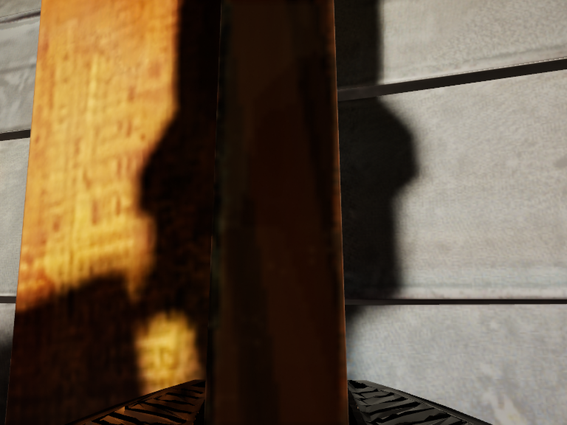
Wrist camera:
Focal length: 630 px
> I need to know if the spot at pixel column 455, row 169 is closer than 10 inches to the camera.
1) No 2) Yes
2
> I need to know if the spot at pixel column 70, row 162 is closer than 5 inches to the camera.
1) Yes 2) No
2
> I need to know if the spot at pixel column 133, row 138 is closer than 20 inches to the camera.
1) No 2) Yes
2
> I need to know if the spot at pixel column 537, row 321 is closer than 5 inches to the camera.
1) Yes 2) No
2
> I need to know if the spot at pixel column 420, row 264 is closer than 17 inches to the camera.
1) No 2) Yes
2
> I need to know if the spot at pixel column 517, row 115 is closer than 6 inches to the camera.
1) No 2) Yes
1
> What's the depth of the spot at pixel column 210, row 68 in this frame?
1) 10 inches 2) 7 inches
1
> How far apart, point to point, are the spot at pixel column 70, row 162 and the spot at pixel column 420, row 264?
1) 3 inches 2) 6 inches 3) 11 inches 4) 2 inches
2
